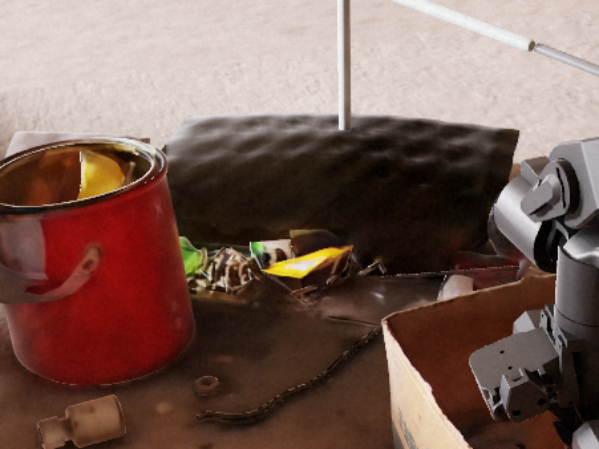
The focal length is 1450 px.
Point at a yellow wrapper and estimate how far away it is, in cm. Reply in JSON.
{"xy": [296, 275], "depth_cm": 131.8}
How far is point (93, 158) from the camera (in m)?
1.24
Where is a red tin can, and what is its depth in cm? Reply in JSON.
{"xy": [145, 328], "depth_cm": 121.1}
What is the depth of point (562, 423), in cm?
102.0
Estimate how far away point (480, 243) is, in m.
1.43
